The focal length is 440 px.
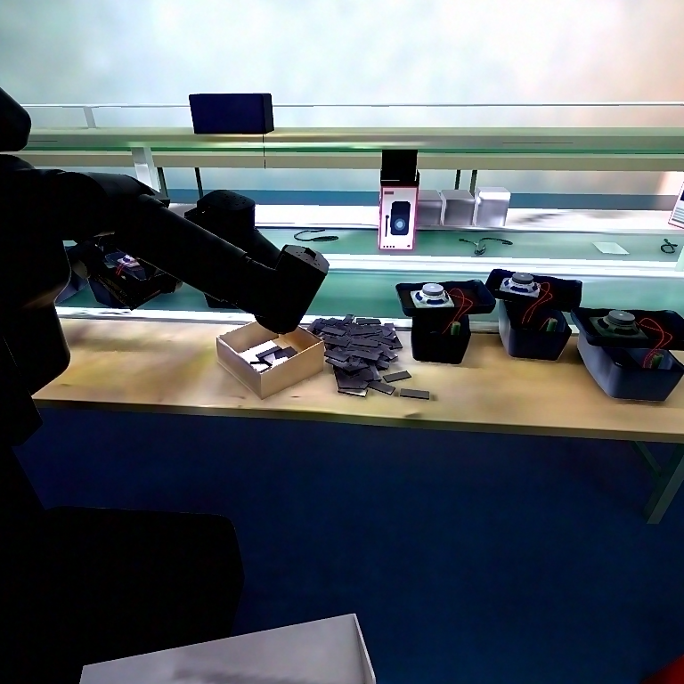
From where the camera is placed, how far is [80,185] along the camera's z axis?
56.4cm

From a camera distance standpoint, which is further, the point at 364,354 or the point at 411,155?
the point at 411,155

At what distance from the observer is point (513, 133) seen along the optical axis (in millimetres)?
1377

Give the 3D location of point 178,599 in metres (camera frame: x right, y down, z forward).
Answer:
(-0.377, 0.595, 1.004)

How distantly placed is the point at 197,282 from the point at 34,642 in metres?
0.689

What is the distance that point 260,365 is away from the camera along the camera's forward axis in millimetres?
1046

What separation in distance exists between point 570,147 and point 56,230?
138.5 centimetres

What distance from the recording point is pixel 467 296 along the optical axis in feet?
3.820

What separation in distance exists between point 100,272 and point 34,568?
63.7 cm

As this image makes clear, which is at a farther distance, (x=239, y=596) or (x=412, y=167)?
(x=412, y=167)

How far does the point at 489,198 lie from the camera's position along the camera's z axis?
200.8cm

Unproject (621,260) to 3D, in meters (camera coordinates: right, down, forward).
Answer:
(1.087, -0.317, 1.696)

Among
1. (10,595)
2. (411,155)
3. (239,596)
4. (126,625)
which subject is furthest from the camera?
(411,155)

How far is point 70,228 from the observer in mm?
583

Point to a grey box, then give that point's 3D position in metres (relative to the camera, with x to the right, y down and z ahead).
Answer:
(457, 208), at (0.542, -0.625, 2.046)

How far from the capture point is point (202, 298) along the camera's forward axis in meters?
1.418

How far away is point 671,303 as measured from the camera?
1368 millimetres

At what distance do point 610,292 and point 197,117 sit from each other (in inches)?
57.35
